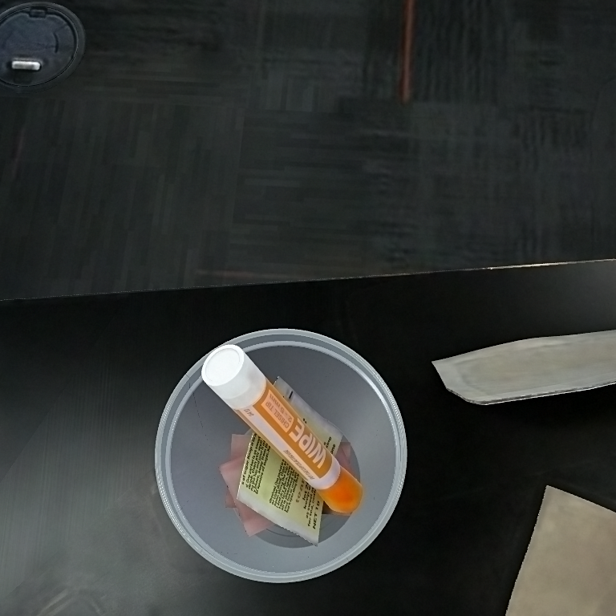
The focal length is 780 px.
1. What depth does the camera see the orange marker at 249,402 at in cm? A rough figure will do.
Approx. 29 cm
